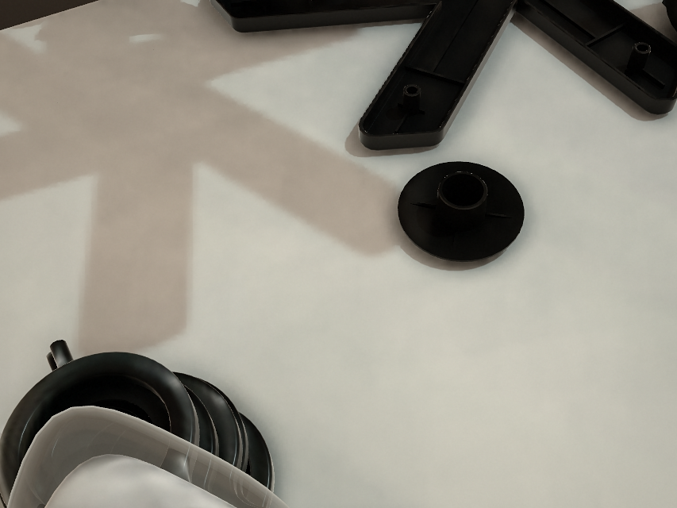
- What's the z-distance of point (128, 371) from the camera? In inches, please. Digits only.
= 8.8
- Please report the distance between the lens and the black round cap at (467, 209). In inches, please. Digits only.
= 11.4
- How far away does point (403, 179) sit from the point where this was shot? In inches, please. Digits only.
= 12.7
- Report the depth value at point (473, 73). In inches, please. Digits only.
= 13.5
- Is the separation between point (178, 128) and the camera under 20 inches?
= yes
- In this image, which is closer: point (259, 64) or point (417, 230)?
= point (417, 230)
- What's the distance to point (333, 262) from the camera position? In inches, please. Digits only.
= 11.8
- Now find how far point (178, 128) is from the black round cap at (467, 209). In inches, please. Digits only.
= 5.5
